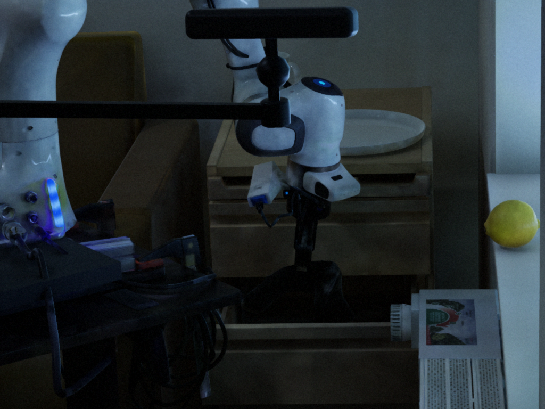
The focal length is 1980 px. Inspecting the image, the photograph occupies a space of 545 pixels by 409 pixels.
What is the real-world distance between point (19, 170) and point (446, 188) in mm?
1563

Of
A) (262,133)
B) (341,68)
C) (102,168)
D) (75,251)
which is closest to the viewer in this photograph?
(75,251)

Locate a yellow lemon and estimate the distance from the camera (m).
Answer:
[521, 217], 2.790 m

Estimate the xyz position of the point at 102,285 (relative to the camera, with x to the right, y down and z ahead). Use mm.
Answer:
(-242, 115, 2819)

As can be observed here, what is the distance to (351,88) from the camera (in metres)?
4.148

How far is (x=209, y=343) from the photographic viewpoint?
2.894m

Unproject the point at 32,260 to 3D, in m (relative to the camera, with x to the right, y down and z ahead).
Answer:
(-0.331, 0.078, 2.736)

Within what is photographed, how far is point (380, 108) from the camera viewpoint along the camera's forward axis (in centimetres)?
379.1

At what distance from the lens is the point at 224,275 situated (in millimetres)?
3491

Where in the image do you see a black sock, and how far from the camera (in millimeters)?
[324, 275], 3316 millimeters

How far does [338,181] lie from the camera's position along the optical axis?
322.4cm

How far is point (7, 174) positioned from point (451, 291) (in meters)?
0.766

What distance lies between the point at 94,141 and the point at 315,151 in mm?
768

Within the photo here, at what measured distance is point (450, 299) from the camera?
3.115 meters

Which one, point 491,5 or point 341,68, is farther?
point 341,68

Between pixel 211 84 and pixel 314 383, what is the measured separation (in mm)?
1061

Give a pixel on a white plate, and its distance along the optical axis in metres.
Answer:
(377,127), 3.638 metres

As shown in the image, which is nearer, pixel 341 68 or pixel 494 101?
pixel 494 101

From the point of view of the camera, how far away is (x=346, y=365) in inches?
128.61

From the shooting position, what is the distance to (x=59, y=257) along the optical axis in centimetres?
274.3
